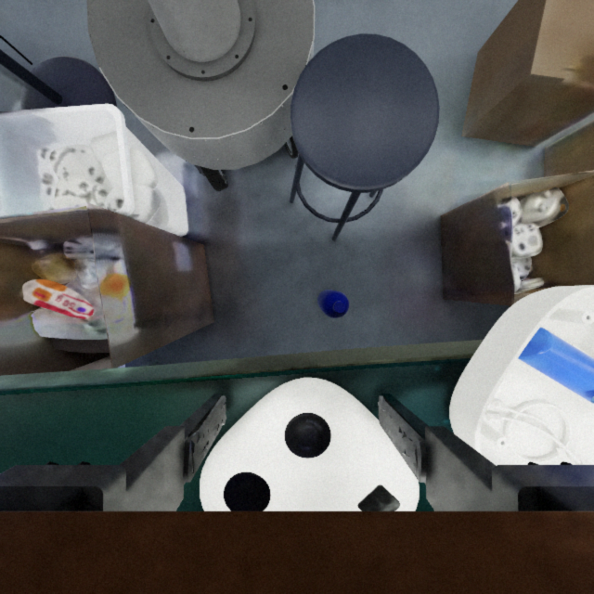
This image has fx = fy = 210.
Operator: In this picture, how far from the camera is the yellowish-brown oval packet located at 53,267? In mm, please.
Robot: Maybe 502 mm.
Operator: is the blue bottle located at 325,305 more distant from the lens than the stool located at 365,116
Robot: Yes
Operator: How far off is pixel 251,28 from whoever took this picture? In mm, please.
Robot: Approximately 497 mm.
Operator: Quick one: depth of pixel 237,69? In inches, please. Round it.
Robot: About 20 in.
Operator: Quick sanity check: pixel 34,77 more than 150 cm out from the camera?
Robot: No
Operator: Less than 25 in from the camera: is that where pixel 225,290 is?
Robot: No
